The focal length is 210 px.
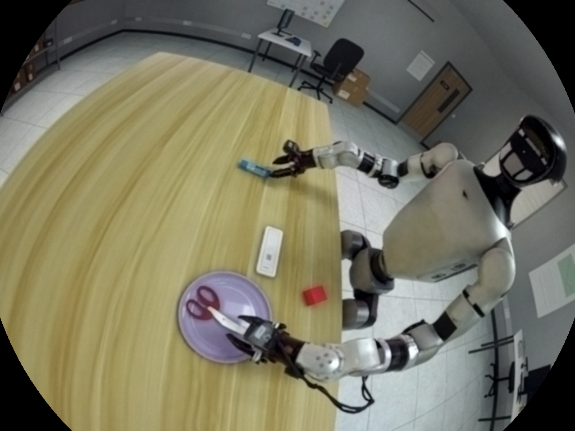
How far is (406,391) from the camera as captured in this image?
1094 millimetres

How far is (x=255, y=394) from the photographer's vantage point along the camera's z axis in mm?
326

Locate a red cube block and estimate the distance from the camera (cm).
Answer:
(310, 298), 46.7 cm

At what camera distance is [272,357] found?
10.56 inches

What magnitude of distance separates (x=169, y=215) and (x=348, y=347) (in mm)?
468

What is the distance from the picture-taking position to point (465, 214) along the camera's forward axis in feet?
0.89

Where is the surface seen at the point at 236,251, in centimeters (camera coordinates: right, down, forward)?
(-12.2, 8.6, 48.6)

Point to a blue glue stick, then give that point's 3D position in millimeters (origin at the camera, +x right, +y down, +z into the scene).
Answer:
(249, 167), at (-116, -145, 616)

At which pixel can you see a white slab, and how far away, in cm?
[268,254], 50.3 cm

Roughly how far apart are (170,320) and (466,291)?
549 millimetres

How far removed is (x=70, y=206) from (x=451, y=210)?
85.8cm

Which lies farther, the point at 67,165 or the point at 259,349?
the point at 67,165

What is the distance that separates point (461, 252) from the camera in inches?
10.73

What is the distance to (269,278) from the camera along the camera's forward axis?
0.48m

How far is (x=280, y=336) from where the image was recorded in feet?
0.90

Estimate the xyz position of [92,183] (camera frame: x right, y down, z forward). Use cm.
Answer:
(-53.1, -8.8, 39.3)

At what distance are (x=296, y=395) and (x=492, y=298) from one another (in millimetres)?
434

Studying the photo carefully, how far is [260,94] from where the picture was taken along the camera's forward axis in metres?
0.93

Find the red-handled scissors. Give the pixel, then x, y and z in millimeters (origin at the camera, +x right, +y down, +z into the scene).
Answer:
(207,315), at (-159, 199, 365)

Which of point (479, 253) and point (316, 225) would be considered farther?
point (316, 225)

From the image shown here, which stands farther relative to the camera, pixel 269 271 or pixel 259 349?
pixel 269 271
